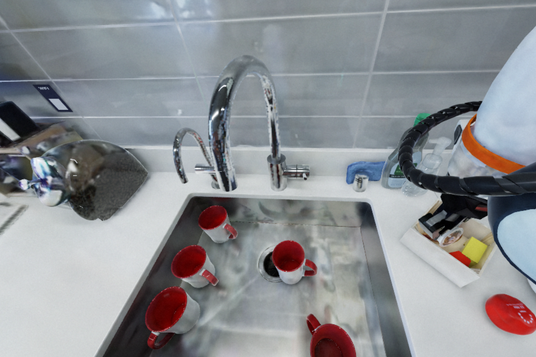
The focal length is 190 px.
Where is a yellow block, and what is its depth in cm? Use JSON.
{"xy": [475, 246], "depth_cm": 42.0}
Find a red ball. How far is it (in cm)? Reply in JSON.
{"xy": [513, 311], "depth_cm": 32.3}
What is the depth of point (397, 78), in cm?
42.9
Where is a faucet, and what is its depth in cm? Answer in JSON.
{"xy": [233, 72], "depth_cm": 26.1}
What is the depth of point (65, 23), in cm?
40.4
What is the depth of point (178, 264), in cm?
53.5
